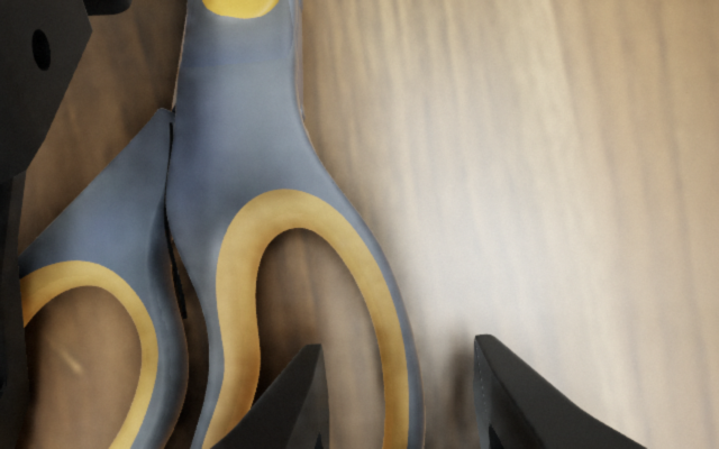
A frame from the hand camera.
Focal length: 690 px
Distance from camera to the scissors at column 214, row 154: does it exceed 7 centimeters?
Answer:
Yep.
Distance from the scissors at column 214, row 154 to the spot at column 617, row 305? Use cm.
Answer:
Approximately 7.9 centimeters.
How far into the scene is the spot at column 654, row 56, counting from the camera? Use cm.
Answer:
Approximately 13.3 centimeters.
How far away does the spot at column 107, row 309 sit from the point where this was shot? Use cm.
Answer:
Approximately 13.3 centimeters.
